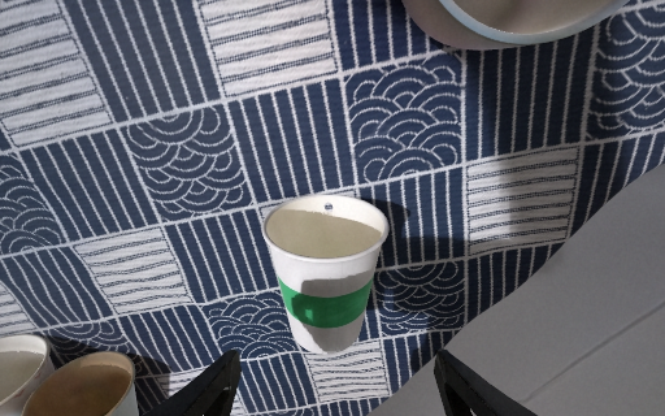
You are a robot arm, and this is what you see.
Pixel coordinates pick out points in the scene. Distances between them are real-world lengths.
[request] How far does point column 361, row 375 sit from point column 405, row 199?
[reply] around 18.2 cm
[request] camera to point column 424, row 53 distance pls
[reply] around 17.2 cm
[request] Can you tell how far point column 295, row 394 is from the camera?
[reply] around 28.6 cm
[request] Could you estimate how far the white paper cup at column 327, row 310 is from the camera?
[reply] around 16.4 cm
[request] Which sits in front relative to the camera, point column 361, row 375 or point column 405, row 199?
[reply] point column 405, row 199
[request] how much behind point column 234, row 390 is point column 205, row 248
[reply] around 10.1 cm
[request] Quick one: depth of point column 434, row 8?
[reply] around 11.3 cm
